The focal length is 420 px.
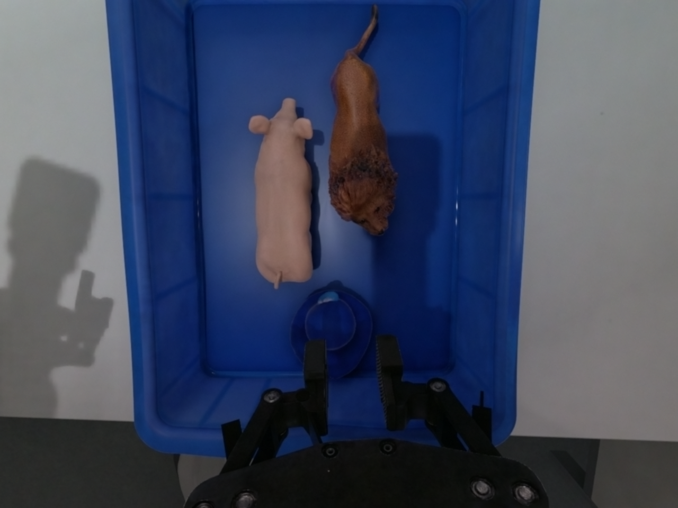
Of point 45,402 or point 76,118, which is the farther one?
point 45,402

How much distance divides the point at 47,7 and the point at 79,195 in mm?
107

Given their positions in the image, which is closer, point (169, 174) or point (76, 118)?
point (169, 174)

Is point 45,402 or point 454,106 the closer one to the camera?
point 454,106

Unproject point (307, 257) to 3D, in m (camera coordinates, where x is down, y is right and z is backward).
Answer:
(0.002, -0.016, -0.212)

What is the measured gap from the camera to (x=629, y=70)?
24.9 cm

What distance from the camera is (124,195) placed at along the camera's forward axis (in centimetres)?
18.4

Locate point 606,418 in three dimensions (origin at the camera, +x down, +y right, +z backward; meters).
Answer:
(0.108, 0.175, -0.277)

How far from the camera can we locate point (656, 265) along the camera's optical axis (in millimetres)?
265

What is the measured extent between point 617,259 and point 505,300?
124mm

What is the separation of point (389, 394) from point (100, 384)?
0.707 feet

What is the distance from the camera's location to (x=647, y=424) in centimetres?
27.8

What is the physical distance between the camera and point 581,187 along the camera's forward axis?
0.258 metres

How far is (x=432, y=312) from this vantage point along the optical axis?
264mm

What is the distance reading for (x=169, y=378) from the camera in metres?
0.214

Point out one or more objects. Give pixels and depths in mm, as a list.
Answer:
- brown animal figurine (358,201): 183 mm
- pink pig figurine (293,190): 208 mm

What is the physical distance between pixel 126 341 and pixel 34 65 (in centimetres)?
17.1

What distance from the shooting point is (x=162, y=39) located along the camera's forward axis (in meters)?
0.206
